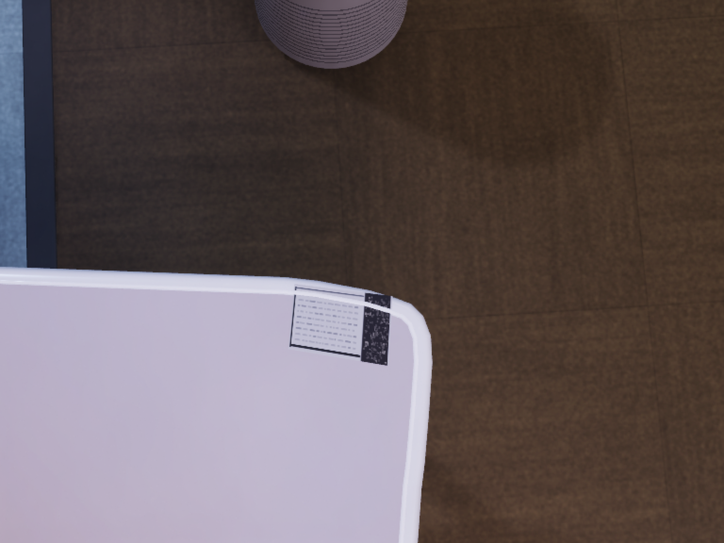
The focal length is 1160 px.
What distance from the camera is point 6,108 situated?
1965 millimetres

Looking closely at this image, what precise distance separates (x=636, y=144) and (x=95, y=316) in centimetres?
112.4

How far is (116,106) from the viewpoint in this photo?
6.474 feet

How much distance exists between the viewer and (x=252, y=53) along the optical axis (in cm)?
199.3

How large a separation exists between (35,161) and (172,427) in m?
0.930

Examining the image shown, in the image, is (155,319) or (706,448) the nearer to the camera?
(155,319)

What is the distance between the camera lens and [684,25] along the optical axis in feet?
6.613

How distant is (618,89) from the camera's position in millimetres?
1995

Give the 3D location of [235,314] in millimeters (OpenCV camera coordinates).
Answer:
(-129, 44, 1180)

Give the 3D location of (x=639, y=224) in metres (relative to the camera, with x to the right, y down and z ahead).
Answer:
(0.470, -0.079, 1.958)

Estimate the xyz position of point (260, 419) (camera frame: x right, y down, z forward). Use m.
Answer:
(-0.102, 0.148, 1.163)

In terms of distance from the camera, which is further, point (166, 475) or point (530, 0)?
point (530, 0)

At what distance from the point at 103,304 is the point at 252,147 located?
0.828 metres

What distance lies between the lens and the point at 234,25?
2000 millimetres

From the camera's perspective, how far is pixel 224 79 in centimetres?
198.5

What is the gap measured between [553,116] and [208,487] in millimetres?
1076

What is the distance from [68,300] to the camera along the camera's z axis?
1.179 meters

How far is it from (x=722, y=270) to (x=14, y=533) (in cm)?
127.3

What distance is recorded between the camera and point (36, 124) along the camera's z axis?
195.7 centimetres

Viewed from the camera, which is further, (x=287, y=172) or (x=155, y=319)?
(x=287, y=172)

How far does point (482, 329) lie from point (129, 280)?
866mm
